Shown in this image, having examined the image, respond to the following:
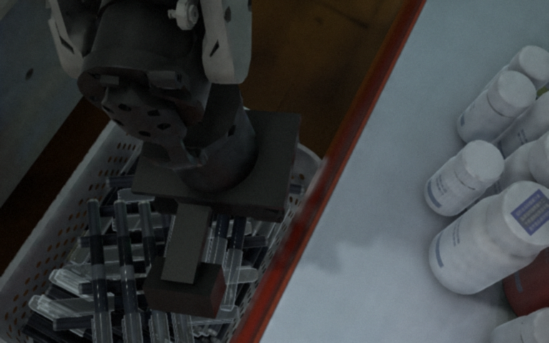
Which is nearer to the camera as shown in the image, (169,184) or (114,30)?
(114,30)

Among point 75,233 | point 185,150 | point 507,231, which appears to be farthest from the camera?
point 75,233

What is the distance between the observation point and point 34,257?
1.640 ft

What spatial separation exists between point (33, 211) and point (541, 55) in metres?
0.423

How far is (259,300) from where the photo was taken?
1.449 feet

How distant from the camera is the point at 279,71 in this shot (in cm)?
71.1

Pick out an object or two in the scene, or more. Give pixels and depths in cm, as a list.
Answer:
- small white bottle (514, 99): 45.6 cm
- large white bottle (517, 229): 37.9 cm
- black pen (126, 265): 51.8 cm

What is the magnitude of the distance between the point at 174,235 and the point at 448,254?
0.170 meters

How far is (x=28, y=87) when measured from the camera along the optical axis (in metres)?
0.461

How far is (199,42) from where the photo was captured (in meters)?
0.325

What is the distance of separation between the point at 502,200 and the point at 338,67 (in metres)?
0.370

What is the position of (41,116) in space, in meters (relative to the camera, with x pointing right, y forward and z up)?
(-0.170, 0.509, 0.040)

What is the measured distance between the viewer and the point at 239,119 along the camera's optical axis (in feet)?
1.282

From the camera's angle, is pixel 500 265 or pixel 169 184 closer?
pixel 500 265

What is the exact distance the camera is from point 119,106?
31.9 cm

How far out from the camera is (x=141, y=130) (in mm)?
339

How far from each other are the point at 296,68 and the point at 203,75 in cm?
39.9

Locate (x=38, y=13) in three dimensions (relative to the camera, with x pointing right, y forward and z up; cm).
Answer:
(-14.2, 42.1, 9.5)
